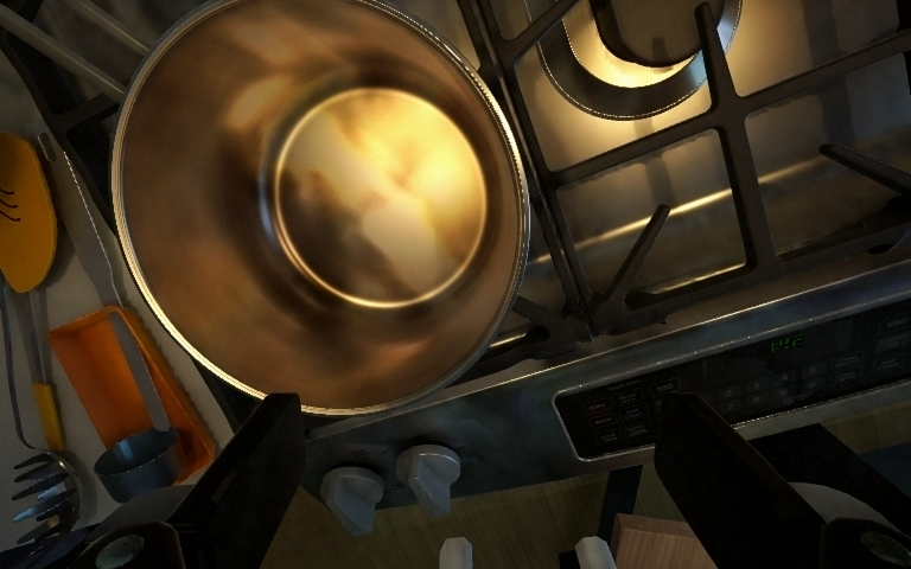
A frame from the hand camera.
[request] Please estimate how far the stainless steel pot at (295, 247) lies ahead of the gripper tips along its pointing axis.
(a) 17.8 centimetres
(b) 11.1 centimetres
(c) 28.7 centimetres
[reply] a
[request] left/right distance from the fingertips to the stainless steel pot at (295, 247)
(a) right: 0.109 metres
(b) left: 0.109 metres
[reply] b
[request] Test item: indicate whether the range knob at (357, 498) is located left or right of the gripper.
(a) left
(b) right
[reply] a
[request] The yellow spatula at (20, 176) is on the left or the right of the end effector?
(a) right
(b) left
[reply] b
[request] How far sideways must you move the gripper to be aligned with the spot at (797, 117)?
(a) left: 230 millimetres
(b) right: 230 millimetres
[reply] b
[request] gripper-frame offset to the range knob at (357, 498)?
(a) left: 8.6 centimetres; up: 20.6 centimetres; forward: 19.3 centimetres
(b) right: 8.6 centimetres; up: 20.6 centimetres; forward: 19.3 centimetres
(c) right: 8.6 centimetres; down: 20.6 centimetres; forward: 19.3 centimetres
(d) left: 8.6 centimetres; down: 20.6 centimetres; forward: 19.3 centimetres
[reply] d
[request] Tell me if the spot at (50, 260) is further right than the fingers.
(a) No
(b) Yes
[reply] a
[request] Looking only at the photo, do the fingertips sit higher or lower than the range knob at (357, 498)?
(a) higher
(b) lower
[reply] a
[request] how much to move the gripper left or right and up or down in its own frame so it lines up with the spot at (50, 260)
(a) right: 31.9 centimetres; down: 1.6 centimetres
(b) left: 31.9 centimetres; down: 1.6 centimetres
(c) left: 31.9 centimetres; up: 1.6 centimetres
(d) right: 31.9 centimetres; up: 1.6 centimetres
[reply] b
